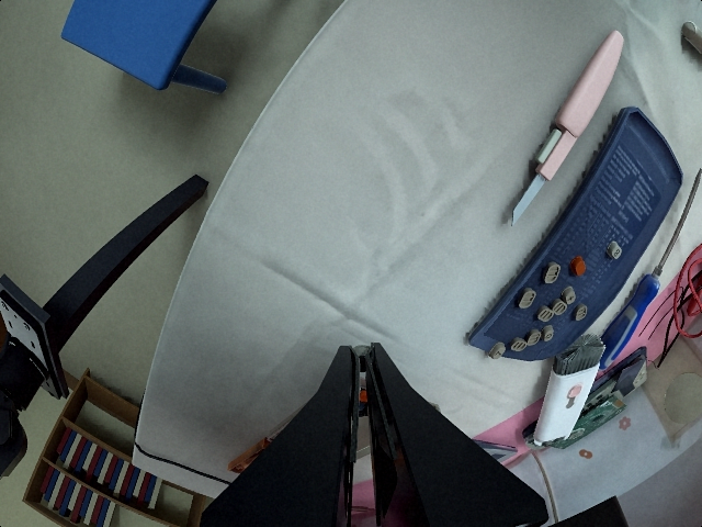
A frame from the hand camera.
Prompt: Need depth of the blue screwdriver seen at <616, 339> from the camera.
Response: 15 cm

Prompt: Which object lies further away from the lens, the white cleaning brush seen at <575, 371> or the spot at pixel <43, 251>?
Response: the spot at pixel <43, 251>

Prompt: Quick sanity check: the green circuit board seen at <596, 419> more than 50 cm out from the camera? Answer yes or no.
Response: no

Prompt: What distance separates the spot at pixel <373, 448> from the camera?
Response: 8 cm

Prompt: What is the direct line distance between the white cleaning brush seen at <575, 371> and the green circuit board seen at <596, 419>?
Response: 14 cm

